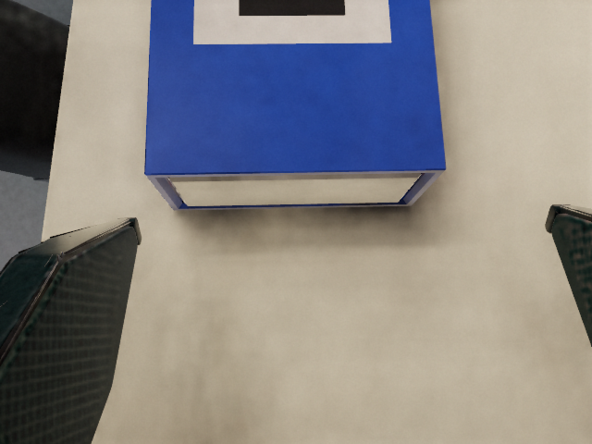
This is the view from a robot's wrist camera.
How far forward along the gripper's axis does the surface at (393, 2) sit relative to the gripper's fingertips? I need it in cm. 4.0 cm along the approach axis.
distance from fingertips to the surface at (138, 188)? I need it in cm. Roughly 6.3 cm.
Would you need to slide right to line up with the surface at (393, 2)? Write 1 for yes and 0 for no. 1
How far is it from the fingertips to the surface at (335, 123)? I need it in cm. Estimated at 2.3 cm.
